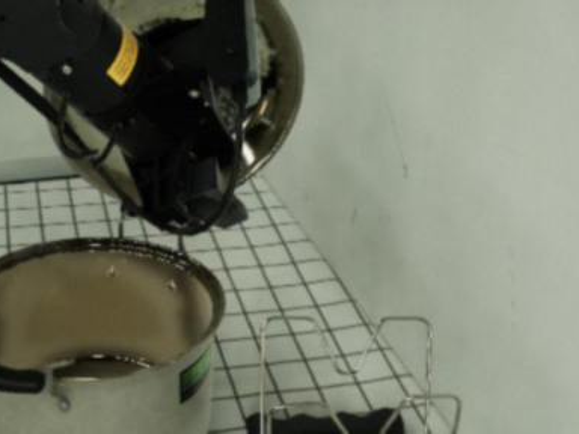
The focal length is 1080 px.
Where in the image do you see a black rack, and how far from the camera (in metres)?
[346,422], 0.959 metres

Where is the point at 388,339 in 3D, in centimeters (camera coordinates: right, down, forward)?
(10.0, 12.5, 109.9)

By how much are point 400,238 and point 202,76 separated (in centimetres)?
46.2

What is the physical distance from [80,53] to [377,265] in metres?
0.564

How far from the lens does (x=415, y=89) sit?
3.209 feet

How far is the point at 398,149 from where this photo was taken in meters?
1.026

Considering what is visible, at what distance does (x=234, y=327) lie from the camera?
1110mm

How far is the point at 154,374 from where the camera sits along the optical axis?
0.834 metres

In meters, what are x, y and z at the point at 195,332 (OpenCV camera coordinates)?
(-0.086, 0.105, 0.983)

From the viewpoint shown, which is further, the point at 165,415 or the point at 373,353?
the point at 373,353

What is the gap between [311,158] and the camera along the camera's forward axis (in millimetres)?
1264

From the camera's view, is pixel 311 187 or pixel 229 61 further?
pixel 311 187

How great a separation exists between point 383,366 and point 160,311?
22.5 centimetres

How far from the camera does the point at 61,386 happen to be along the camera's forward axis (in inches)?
32.03

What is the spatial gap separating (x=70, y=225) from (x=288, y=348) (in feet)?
1.180

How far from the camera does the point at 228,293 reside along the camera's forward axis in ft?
3.842

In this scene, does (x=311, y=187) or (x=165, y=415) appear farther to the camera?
(x=311, y=187)

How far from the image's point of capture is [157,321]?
3.332 ft
